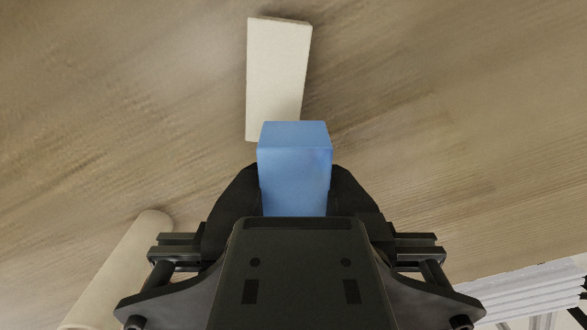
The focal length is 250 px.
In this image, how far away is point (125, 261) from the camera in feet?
0.545

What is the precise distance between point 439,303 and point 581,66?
0.612ft

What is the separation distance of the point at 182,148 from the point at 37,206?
0.144 metres

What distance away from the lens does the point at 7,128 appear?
0.166 m

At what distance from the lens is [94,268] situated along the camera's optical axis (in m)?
0.249

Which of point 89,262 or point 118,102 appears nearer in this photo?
point 118,102

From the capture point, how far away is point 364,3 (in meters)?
0.130

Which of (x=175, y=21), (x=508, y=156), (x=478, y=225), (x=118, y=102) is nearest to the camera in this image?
(x=175, y=21)

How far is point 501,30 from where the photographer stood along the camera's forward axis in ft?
0.453

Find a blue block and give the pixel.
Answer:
(299,167)

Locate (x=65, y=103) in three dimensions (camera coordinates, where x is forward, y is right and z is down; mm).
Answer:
(157, -146, -40)

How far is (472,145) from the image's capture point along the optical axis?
0.178 metres

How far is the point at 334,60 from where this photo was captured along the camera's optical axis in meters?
0.145

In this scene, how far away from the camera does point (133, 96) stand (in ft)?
0.511

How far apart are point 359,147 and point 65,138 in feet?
0.675

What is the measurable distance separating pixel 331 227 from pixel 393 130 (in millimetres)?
140

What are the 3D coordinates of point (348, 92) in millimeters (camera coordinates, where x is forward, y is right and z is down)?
(156, 34, -46)

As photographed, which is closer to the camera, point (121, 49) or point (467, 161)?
point (121, 49)
